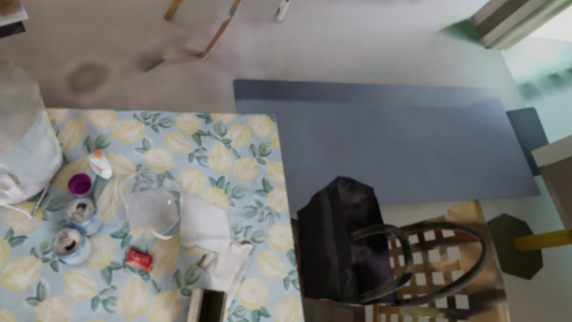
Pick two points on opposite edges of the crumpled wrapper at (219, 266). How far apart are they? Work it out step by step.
True size ≈ 11.8 cm
Edges: (199, 257), (242, 276)
Size in the image = √((242 − 199)² + (276 − 257)²) = 47 px
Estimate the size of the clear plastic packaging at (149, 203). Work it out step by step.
True size ≈ 17.2 cm
Edges: (112, 201), (182, 206)
Size in the image = √((182 − 112)² + (206 − 201)²) = 70 px
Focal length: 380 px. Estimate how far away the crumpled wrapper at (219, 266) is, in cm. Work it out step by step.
Distance = focal length × true size / size in the image = 380 × 11.8 / 47 = 95.4 cm
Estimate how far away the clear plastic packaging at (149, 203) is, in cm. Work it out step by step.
Distance = focal length × true size / size in the image = 380 × 17.2 / 70 = 93.4 cm
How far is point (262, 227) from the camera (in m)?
1.010
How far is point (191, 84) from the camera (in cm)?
201.8
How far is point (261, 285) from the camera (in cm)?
94.7
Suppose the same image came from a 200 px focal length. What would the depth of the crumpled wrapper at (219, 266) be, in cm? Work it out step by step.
Distance = focal length × true size / size in the image = 200 × 11.8 / 47 = 50.2 cm
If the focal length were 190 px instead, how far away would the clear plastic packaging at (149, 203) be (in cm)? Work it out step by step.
Distance = focal length × true size / size in the image = 190 × 17.2 / 70 = 46.7 cm
